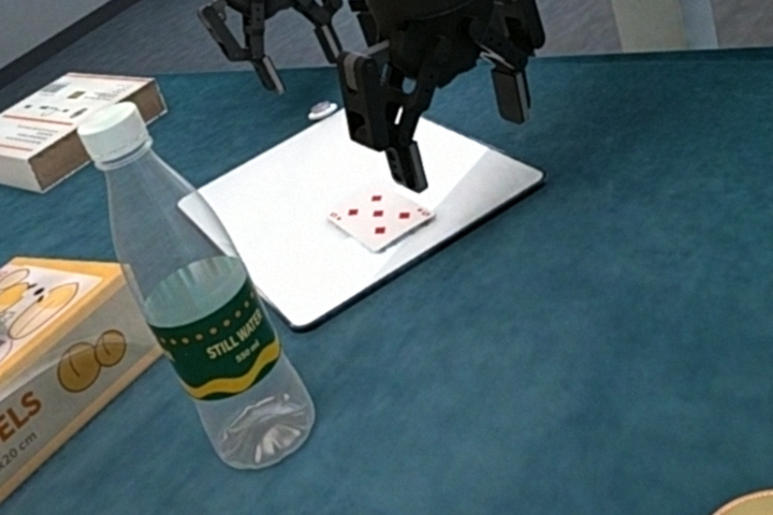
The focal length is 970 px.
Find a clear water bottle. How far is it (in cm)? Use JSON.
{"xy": [155, 240], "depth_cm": 48.4}
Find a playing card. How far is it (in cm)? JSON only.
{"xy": [358, 218], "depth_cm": 74.1}
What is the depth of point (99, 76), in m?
1.207
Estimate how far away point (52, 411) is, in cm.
63.1
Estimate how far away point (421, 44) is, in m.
0.570
